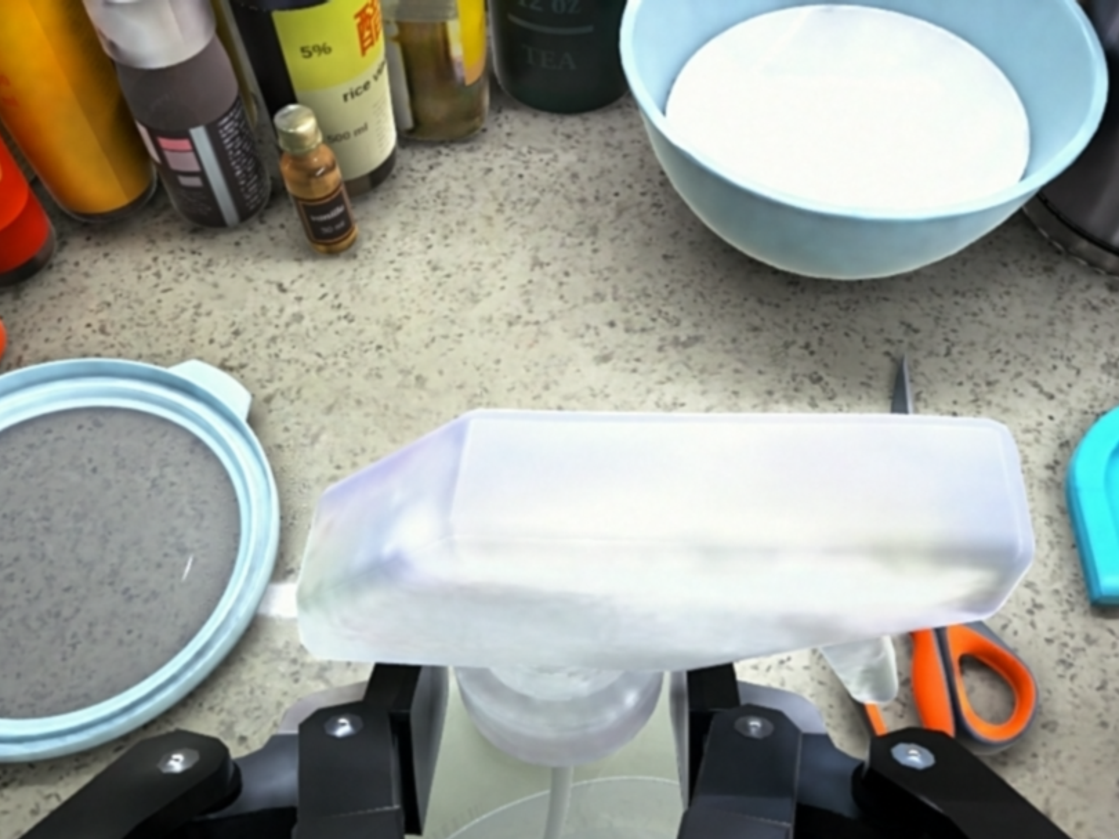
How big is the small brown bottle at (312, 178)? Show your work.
True size ≈ 7.5 cm
Opposite edges: (288, 106), (337, 252)
Apparent size = √((337 − 288)² + (252 − 106)²) = 154 px
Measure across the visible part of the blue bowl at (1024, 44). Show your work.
True size ≈ 18.7 cm
Opposite edges: (649, 139), (1089, 139)
Apparent size = 1089 − 649 = 440 px
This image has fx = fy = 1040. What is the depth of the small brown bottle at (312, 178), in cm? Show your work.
Depth = focal length × true size ÷ apparent size = 1040 × 7.5 ÷ 154 = 50.6 cm
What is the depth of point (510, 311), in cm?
52.0
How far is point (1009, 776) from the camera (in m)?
0.410
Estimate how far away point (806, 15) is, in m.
0.551
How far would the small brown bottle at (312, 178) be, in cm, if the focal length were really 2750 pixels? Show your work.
Depth = focal length × true size ÷ apparent size = 2750 × 7.5 ÷ 154 = 133.9 cm
